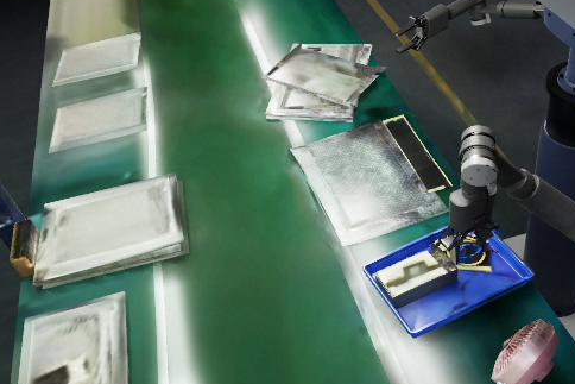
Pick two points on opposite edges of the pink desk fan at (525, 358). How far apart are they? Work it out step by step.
True size ≈ 14.4 cm
Opposite edges: (495, 382), (557, 334)
Size in pixels = √((557 − 495)² + (382 − 334)²) = 78 px
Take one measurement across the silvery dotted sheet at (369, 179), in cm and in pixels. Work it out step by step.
True size ≈ 28.2 cm
Opposite edges: (323, 205), (407, 159)
Size in pixels = √((407 − 323)² + (205 − 159)²) = 96 px
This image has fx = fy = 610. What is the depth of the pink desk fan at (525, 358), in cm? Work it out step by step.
Depth = focal length × true size ÷ size in pixels = 610 × 14.4 ÷ 78 = 112.6 cm
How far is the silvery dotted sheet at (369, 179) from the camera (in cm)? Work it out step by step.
Depth = focal length × true size ÷ size in pixels = 610 × 28.2 ÷ 96 = 179.2 cm
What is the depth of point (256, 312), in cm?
149.0
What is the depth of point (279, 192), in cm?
176.8
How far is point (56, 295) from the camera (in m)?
1.685
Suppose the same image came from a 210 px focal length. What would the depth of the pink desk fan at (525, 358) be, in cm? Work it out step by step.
Depth = focal length × true size ÷ size in pixels = 210 × 14.4 ÷ 78 = 38.8 cm
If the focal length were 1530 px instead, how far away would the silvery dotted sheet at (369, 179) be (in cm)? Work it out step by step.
Depth = focal length × true size ÷ size in pixels = 1530 × 28.2 ÷ 96 = 449.4 cm
